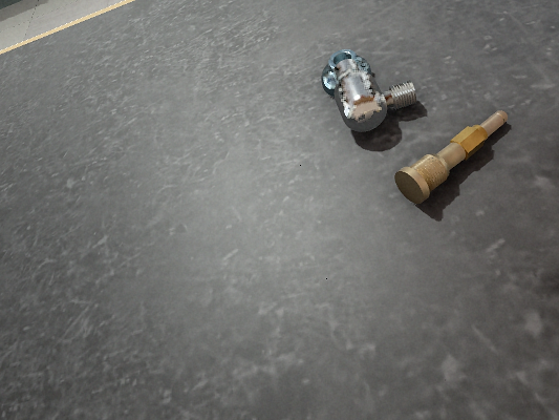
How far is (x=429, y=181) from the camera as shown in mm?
246

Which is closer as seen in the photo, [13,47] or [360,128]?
[360,128]

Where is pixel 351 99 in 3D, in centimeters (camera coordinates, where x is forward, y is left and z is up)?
(28.0, -4.9, 7.5)

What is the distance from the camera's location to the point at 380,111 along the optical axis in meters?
0.28

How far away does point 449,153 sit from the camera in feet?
0.83

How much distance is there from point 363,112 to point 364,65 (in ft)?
0.21

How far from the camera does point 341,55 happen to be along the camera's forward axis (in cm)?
32.3

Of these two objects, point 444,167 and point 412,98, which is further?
point 412,98

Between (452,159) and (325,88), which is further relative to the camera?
(325,88)

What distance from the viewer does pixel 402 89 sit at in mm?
289

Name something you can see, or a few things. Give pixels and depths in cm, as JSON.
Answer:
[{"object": "spindle", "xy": [499, 117], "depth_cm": 26.3}, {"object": "brass nut", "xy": [478, 133], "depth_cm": 25.6}]

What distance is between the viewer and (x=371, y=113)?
11.00 inches

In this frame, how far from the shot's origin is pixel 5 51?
0.56m

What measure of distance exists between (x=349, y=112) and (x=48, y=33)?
475mm

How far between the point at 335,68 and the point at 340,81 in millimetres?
24

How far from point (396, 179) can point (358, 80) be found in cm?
7.8

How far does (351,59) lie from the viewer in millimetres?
311

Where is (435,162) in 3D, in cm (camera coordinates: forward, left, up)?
(24.8, -9.4, 2.9)
